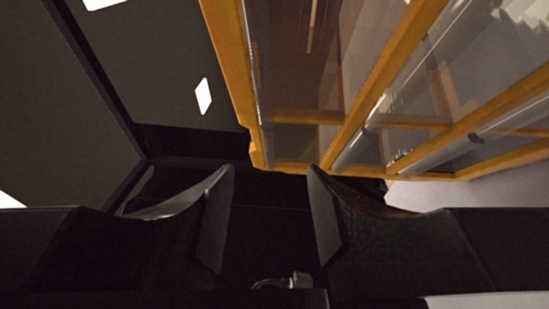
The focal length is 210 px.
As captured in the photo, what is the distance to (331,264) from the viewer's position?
107 millimetres

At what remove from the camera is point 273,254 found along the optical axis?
1.25 m

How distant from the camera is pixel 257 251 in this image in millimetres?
1253

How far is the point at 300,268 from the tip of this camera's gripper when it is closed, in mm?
1272

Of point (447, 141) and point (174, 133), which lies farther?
point (174, 133)

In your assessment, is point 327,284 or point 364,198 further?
point 327,284

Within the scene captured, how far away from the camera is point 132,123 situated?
137.6cm

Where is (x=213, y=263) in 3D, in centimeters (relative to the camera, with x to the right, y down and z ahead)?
(-3.0, 5.3, 10.1)

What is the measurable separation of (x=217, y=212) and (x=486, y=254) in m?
0.10

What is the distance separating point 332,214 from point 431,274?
0.171 feet

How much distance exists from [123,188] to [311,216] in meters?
1.26

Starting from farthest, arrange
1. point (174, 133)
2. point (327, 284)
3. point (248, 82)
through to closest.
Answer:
1. point (174, 133)
2. point (327, 284)
3. point (248, 82)

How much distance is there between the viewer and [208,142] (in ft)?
5.10

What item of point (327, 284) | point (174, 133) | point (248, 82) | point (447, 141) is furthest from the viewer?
point (174, 133)

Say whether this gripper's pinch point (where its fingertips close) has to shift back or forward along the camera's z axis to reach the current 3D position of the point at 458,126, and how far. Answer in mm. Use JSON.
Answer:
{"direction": "forward", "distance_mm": 32}

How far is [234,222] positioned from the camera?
1.40 metres

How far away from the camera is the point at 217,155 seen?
1.63 metres

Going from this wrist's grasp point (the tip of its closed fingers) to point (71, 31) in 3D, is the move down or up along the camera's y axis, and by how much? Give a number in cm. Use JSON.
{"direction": "up", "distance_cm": 58.1}

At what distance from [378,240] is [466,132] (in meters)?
0.18

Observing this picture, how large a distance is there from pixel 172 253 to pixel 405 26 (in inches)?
5.31

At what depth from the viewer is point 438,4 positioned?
0.280 feet

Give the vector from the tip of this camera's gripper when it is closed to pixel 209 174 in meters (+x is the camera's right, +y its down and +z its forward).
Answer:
(-0.539, 0.163, 1.578)

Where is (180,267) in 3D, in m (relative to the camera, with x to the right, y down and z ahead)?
(-0.033, 0.039, 0.071)

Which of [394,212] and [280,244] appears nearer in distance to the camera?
[394,212]

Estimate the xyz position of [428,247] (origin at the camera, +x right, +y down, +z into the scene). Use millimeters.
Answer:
(29, 18, 39)

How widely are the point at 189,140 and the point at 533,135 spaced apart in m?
1.62

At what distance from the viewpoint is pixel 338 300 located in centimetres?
9.8
